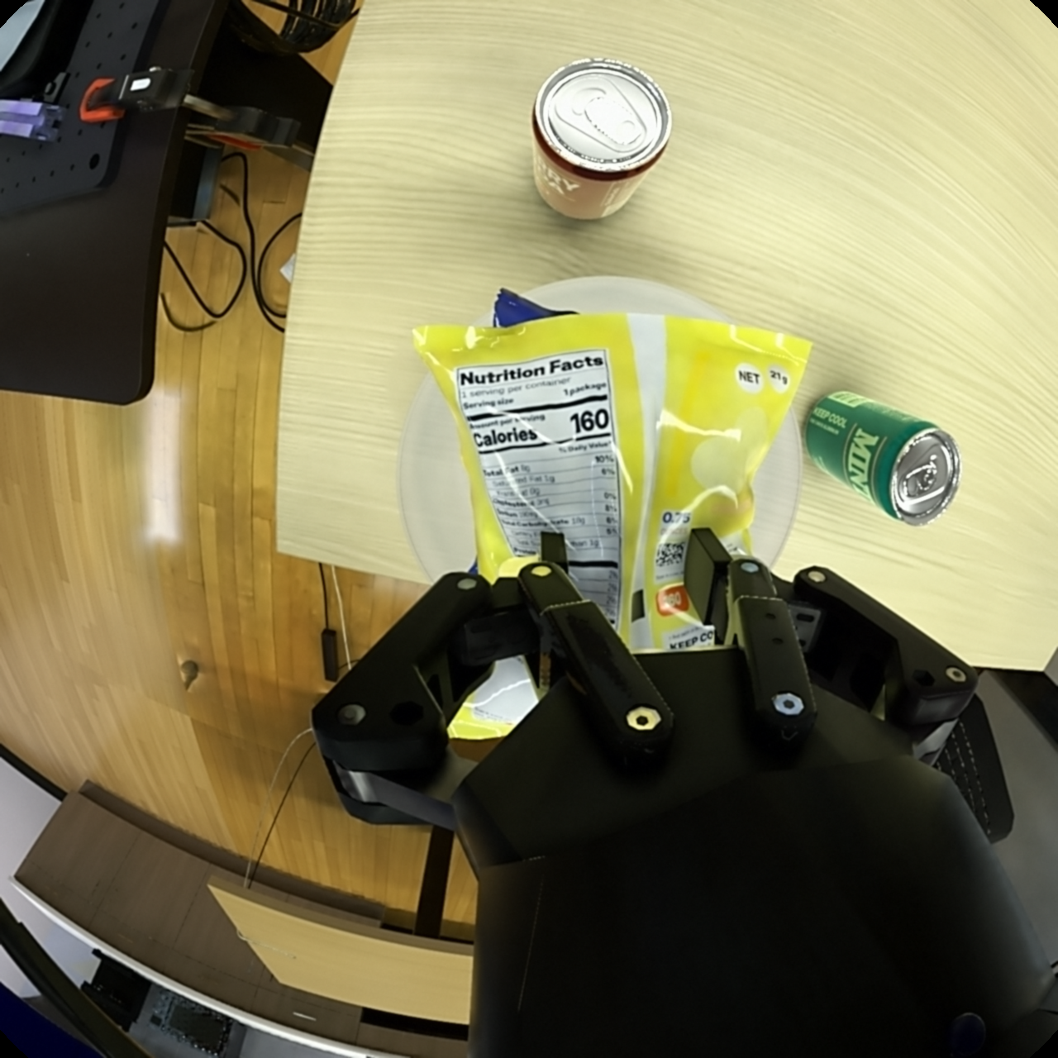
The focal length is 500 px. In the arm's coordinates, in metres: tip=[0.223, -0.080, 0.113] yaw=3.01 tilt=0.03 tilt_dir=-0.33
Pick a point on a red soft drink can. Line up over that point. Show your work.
Red soft drink can: at (614, 150)
Going straight down, the gripper lands at: (608, 508)
Gap right in the image ≈ 0.003 m
Gap up in the image ≈ 0.146 m
Image right, in the arm's axes = (cos(yaw), sin(yaw)) = (cos(3.01), sin(3.01)) = (-0.991, 0.131)
Image up, in the arm's axes = (-sin(yaw), cos(yaw)) = (-0.131, -0.991)
Move = gap right × image right + gap up × image up = 0.003 × (-0.991, 0.131) + 0.146 × (-0.131, -0.991) = (-0.022, -0.144) m
New position = tip + move = (0.223, -0.080) + (-0.022, -0.144) = (0.201, -0.224) m
Length of the move = √((-0.022)² + (-0.144)²) = 0.146 m
Lined up before the move (within 0.02 m)? 0.146 ≥ 0.02, so no
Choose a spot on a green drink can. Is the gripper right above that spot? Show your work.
Green drink can: at (912, 479)
Going straight down, the gripper lands at: (608, 508)
Gap right in the image ≈ 0.167 m
Gap up in the image ≈ 0.010 m
Image right, in the arm's axes = (cos(yaw), sin(yaw)) = (cos(3.01), sin(3.01)) = (-0.991, 0.131)
Image up, in the arm's axes = (-sin(yaw), cos(yaw)) = (-0.131, -0.991)
Move = gap right × image right + gap up × image up = 0.167 × (-0.991, 0.131) + 0.010 × (-0.131, -0.991) = (-0.167, 0.012) m
New position = tip + move = (0.223, -0.080) + (-0.167, 0.012) = (0.056, -0.068) m
Length of the move = √((-0.167)² + 0.012²) = 0.167 m
Lined up (within 0.02 m)? 0.167 ≥ 0.02, so no
